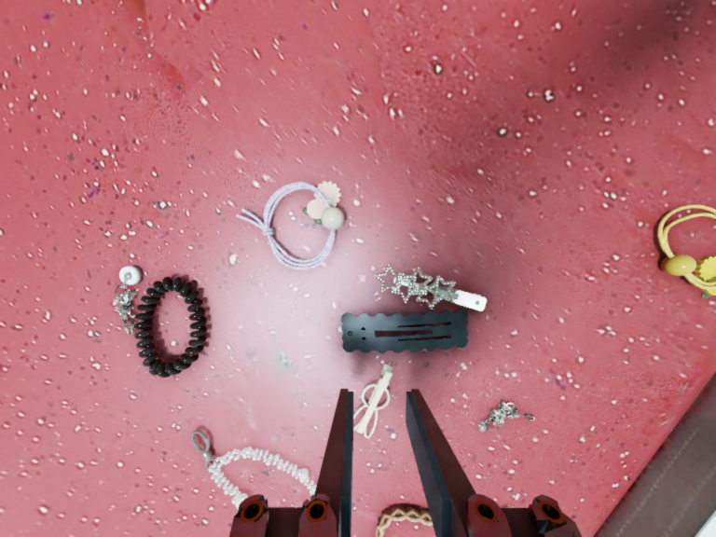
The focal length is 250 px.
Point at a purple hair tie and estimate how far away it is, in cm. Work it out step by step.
Location: (324, 200)
Edges: (271, 246), (336, 184)
Span in pixels = sqrt((336 - 271)^2 + (246 - 184)^2) = 90 px
Actual span: about 5.7 cm
Depth = focal length * actual span / span in pixels = 250 * 5.7 / 90 = 15.8 cm
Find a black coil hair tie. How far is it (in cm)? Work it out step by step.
Location: (173, 284)
Edges: (165, 277), (174, 375)
Span in pixels = sqrt((174 - 165)^2 + (375 - 277)^2) = 98 px
Actual span: about 6.5 cm
Depth = focal length * actual span / span in pixels = 250 * 6.5 / 98 = 16.6 cm
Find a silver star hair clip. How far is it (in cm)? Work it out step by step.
Location: (419, 289)
Edges: (374, 275), (485, 303)
Span in pixels = sqrt((485 - 374)^2 + (303 - 275)^2) = 114 px
Actual span: about 7.2 cm
Depth = focal length * actual span / span in pixels = 250 * 7.2 / 114 = 15.8 cm
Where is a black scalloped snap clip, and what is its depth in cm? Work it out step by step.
Location: (459, 340)
Edges: (343, 334), (466, 328)
Span in pixels = sqrt((466 - 343)^2 + (334 - 328)^2) = 123 px
Actual span: about 8.4 cm
Depth = focal length * actual span / span in pixels = 250 * 8.4 / 123 = 17.1 cm
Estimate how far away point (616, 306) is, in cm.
16.5
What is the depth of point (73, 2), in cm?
15.0
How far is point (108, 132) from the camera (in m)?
0.158
